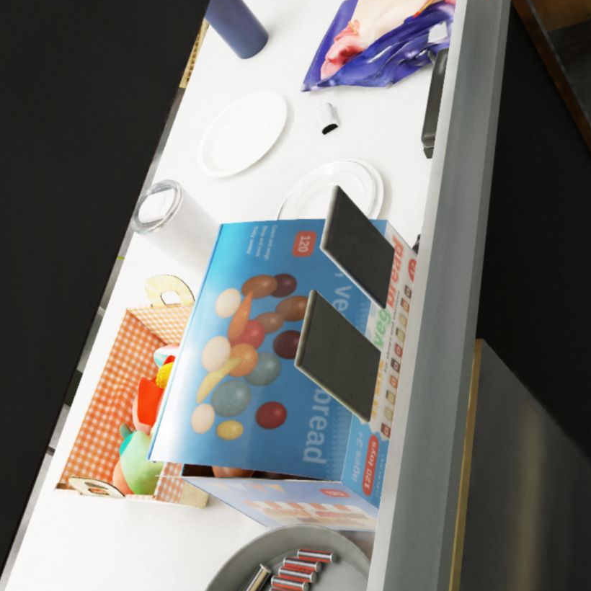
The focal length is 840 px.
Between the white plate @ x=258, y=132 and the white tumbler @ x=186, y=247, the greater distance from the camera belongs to the white plate.
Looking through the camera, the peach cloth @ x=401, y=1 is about 48 inches away.
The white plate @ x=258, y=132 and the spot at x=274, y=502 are 27 inches apart.
